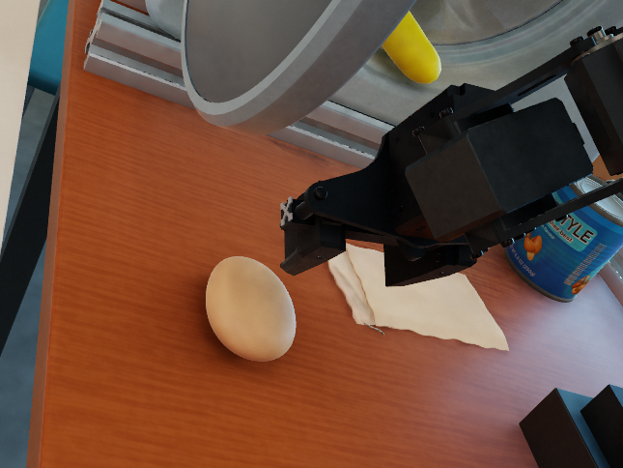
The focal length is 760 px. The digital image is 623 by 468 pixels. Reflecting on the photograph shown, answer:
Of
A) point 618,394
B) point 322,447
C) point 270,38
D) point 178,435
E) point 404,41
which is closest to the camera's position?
point 270,38

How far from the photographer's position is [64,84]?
0.504 meters

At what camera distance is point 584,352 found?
546 mm

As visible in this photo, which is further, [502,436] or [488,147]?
[502,436]

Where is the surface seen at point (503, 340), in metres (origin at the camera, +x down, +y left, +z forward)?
(0.069, -0.123, 0.495)

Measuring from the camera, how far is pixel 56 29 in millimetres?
1166

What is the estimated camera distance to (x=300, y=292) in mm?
431

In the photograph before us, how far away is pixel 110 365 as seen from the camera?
0.321 metres

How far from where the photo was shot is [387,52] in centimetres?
56.3

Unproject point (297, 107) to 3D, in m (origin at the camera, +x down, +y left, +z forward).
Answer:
(-0.045, 0.005, 0.274)

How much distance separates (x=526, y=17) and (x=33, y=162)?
0.537m

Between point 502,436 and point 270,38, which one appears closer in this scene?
point 270,38

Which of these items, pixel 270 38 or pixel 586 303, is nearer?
pixel 270 38

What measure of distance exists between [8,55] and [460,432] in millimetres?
365

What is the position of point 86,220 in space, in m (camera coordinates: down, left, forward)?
(-0.007, 0.115, 0.386)

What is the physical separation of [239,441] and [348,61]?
0.552 feet

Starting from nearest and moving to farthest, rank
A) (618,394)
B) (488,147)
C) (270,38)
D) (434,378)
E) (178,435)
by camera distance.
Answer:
(488,147)
(270,38)
(178,435)
(618,394)
(434,378)

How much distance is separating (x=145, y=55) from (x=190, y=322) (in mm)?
216

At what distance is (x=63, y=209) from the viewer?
0.384 metres

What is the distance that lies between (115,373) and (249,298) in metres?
0.071

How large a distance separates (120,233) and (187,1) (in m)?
0.130

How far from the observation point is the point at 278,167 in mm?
533

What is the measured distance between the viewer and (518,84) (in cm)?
23.9
